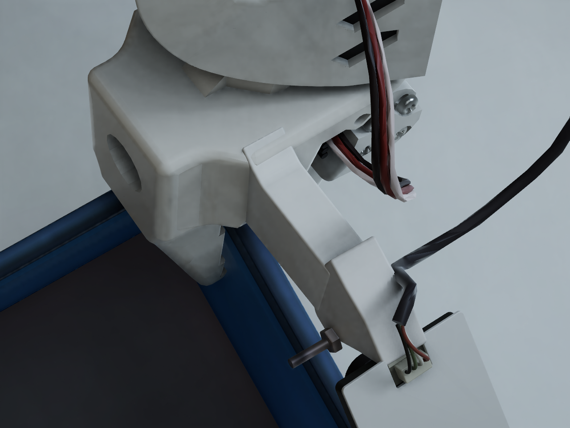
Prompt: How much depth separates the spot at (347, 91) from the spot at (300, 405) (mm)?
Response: ~81 millimeters.

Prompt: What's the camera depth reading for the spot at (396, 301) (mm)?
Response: ~433 millimeters.

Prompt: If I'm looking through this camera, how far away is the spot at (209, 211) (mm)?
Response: ~466 millimeters.

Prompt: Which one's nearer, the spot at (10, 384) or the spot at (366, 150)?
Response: The spot at (366, 150).

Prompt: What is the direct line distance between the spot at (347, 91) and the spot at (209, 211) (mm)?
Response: ~42 millimeters.

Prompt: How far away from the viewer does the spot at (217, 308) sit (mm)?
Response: ~556 millimeters.

